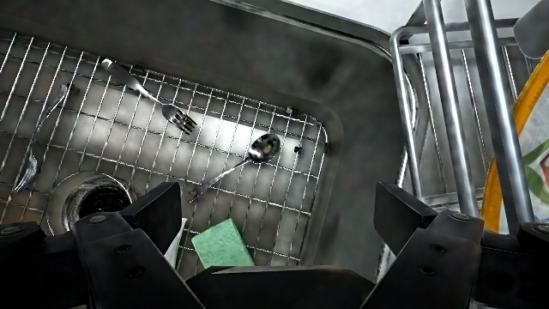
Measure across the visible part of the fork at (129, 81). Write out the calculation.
Actual size ~ 14.6 cm
Edges: (102, 61), (175, 115)
Apparent size = sqrt((175 - 102)**2 + (115 - 61)**2) = 91 px
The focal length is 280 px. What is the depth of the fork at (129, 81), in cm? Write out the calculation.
Distance from the camera = focal length * actual size / apparent size = 280 * 14.6 / 91 = 44.9 cm
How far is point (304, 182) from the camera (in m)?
0.472
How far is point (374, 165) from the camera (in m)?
0.320
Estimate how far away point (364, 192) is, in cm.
32.5
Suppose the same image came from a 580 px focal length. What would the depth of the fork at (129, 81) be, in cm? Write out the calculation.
Distance from the camera = focal length * actual size / apparent size = 580 * 14.6 / 91 = 93.1 cm
